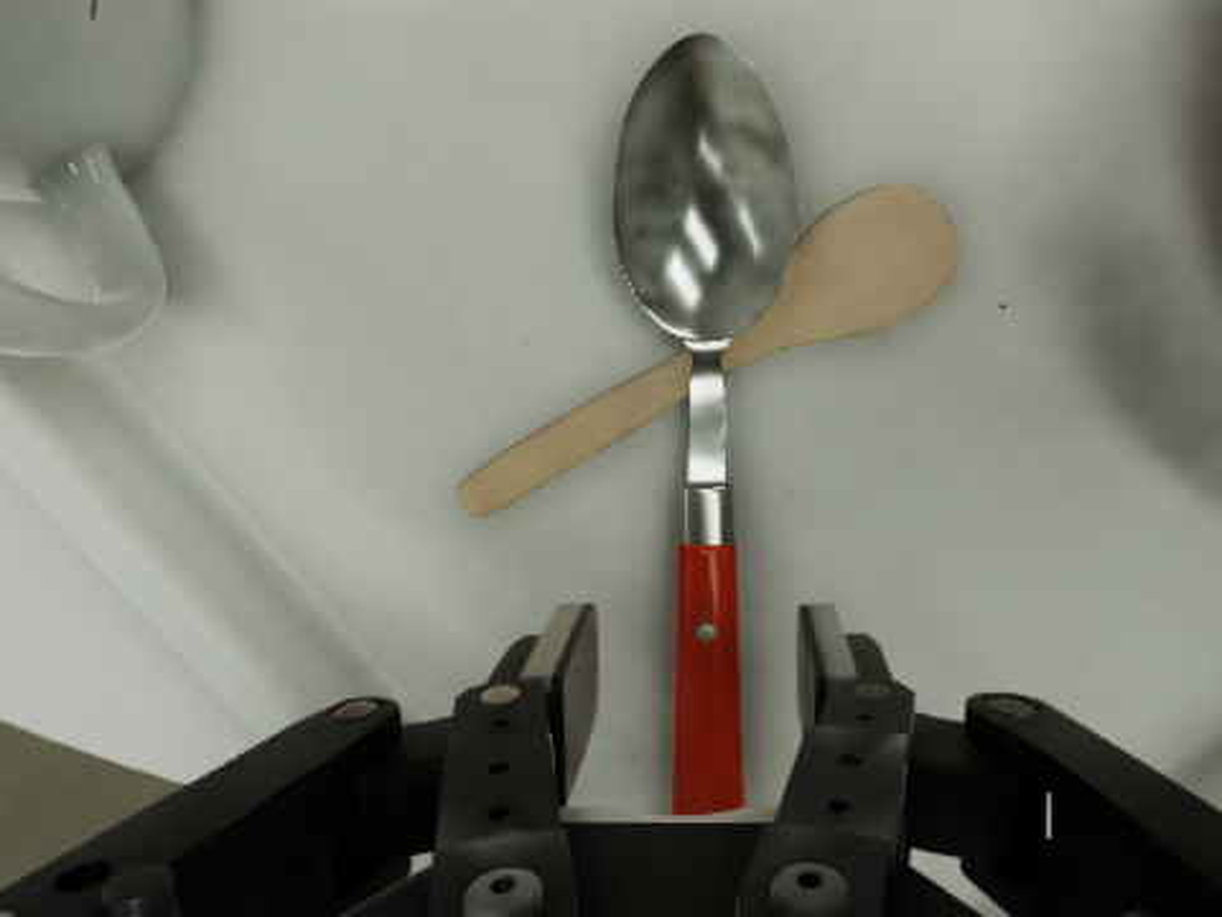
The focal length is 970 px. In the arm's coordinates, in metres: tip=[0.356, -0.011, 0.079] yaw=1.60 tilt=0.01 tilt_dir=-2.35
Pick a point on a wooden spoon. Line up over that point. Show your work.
Wooden spoon: pixel (843, 250)
Spot straight below the gripper: (706, 586)
Error right in the picture: about 0.030 m
Error up in the picture: about 0.075 m
Picture right, in the arm's axes = (cos(yaw), sin(yaw)) = (cos(1.60), sin(1.60)) = (-0.029, 1.000)
Picture up, in the arm's axes = (-sin(yaw), cos(yaw)) = (-1.000, -0.029)
Move = error right * picture right + error up * picture up = 0.030 * (-0.029, 1.000) + 0.075 * (-1.000, -0.029) = (-0.076, 0.028) m
Goal = tip + move = (0.356, -0.011) + (-0.076, 0.028) = (0.280, 0.017) m
Distance to move = sqrt((-0.076)^2 + 0.028^2) = 0.081 m
Lined up before the move (within 0.02 m)? 0.081 >= 0.02, so no
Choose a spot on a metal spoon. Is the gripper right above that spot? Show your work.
Metal spoon: pixel (693, 207)
Spot straight below the gripper: (706, 586)
Error right in the picture: about -0.003 m
Error up in the picture: about 0.084 m
Picture right, in the arm's axes = (cos(yaw), sin(yaw)) = (cos(1.60), sin(1.60)) = (-0.029, 1.000)
Picture up, in the arm's axes = (-sin(yaw), cos(yaw)) = (-1.000, -0.029)
Move = error right * picture right + error up * picture up = -0.003 * (-0.029, 1.000) + 0.084 * (-1.000, -0.029) = (-0.084, -0.005) m
Goal = tip + move = (0.356, -0.011) + (-0.084, -0.005) = (0.272, -0.016) m
Distance to move = sqrt((-0.084)^2 + (-0.005)^2) = 0.084 m
Lined up (within 0.02 m)? 0.084 >= 0.02, so no
